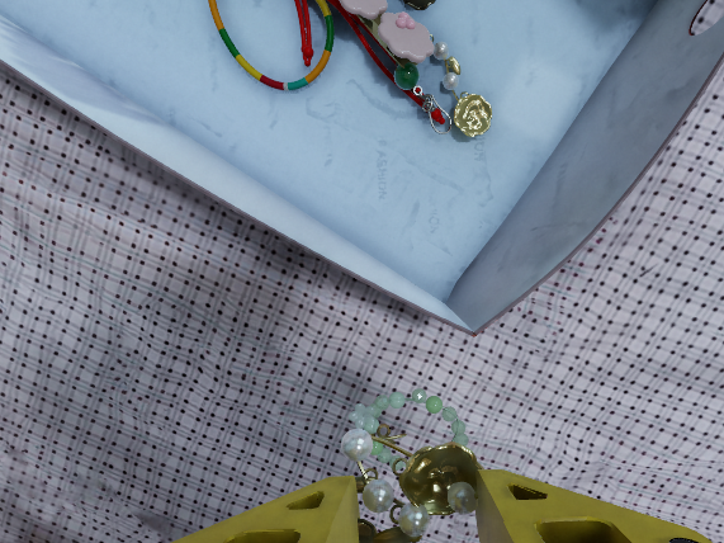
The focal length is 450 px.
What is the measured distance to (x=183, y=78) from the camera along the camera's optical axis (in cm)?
19.6

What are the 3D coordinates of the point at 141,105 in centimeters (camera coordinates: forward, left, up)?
(19.9, 9.0, 6.8)

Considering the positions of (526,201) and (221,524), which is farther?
(526,201)

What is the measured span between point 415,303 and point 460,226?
5.8cm

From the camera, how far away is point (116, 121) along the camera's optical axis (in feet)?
0.54

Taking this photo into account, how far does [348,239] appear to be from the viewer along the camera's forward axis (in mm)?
201

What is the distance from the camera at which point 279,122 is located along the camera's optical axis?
19.6 centimetres

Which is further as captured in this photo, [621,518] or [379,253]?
[379,253]

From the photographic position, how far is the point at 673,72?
0.480 feet

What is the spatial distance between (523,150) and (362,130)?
6.9cm

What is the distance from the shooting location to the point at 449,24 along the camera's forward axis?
18.4 cm

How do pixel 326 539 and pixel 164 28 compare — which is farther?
pixel 164 28

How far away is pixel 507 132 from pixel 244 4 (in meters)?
0.12

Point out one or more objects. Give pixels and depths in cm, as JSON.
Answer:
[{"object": "green bead earring", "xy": [401, 75], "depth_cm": 17.7}, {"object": "green beaded bracelet", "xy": [370, 424], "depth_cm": 20.8}, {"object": "gold flower pearl earring", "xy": [459, 467], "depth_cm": 8.5}, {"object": "pink flower hair clip", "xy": [389, 33], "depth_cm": 16.7}]

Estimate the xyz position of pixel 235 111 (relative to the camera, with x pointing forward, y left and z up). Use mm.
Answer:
(196, 52, 66)

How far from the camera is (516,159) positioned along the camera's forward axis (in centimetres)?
19.1

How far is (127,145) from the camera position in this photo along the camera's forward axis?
6.08 inches

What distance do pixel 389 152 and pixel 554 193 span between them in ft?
0.23
